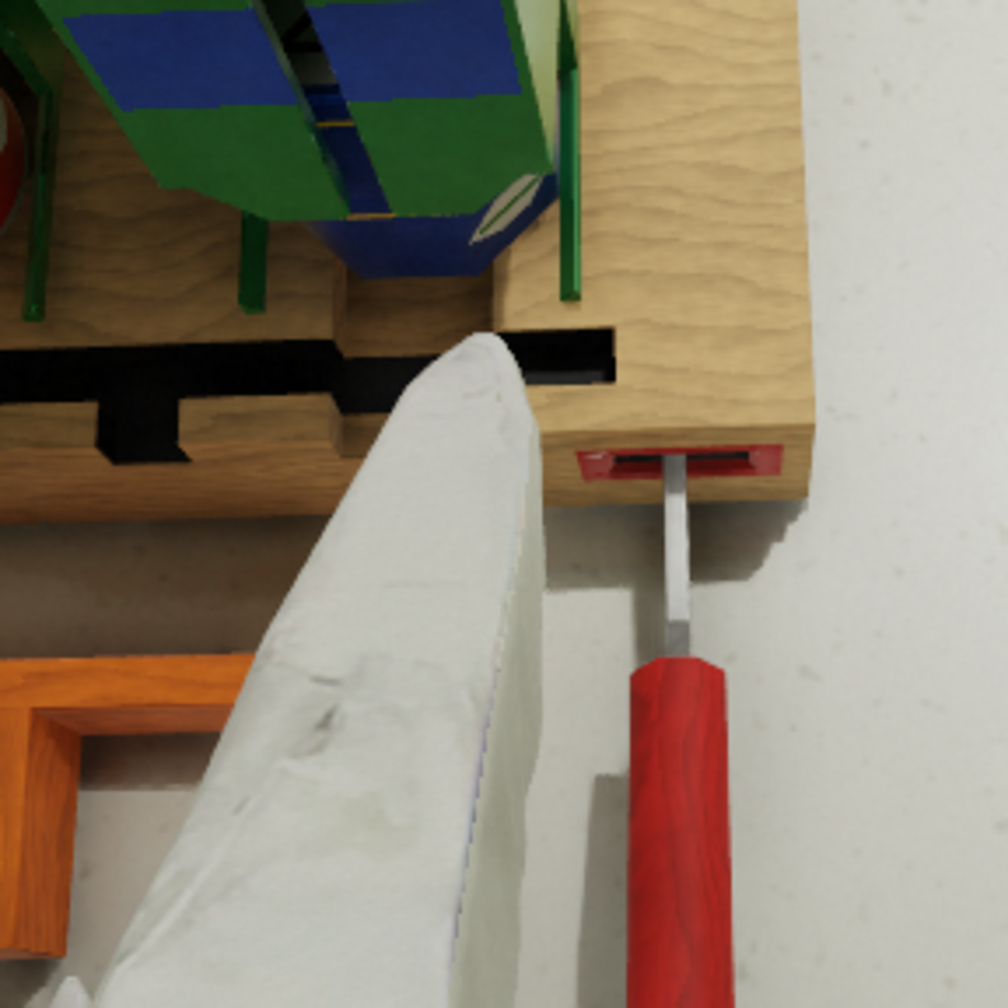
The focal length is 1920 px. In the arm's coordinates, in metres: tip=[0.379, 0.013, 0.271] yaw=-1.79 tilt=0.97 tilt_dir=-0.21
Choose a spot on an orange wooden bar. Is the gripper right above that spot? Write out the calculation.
Orange wooden bar: at (36, 810)
Going straight down, the gripper lands at: (787, 860)
Gap right in the picture: about -0.145 m
Gap up in the picture: about 0.004 m
Picture right, in the arm's axes = (cos(yaw), sin(yaw)) = (cos(-1.79), sin(-1.79)) = (-0.217, -0.976)
Picture up, in the arm's axes = (-sin(yaw), cos(yaw)) = (0.976, -0.217)
Move = gap right * picture right + gap up * picture up = -0.145 * (-0.217, -0.976) + 0.004 * (0.976, -0.217) = (0.035, 0.141) m
Goal = tip + move = (0.379, 0.013) + (0.035, 0.141) = (0.414, 0.154) m
Distance to move = sqrt(0.035^2 + 0.141^2) = 0.145 m
Lined up (within 0.02 m)? 0.145 >= 0.02, so no
